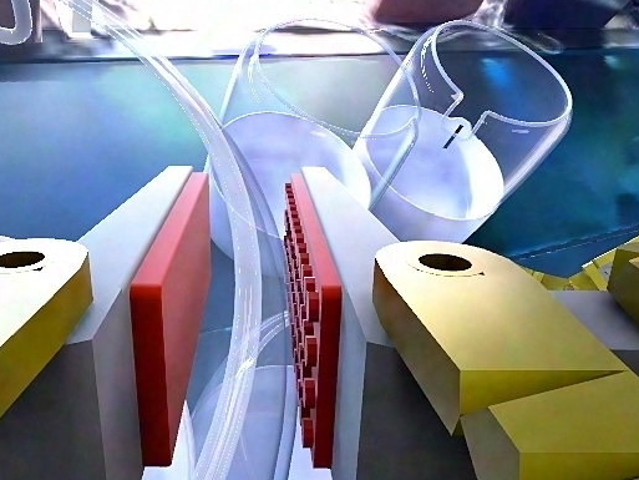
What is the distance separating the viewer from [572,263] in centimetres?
76.6

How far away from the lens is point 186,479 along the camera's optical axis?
0.585 feet

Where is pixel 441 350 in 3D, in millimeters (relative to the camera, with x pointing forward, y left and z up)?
(32, -6, -6)

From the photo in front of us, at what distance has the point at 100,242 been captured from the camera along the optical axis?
60 mm

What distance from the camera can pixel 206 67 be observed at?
2.409ft

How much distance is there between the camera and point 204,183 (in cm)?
9.6

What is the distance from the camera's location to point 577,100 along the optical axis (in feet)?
3.359

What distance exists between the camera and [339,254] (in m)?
0.060

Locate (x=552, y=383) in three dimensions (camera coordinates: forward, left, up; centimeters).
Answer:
(3.1, -1.2, -0.7)

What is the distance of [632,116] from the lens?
1056 millimetres

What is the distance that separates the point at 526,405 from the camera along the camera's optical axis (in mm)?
27
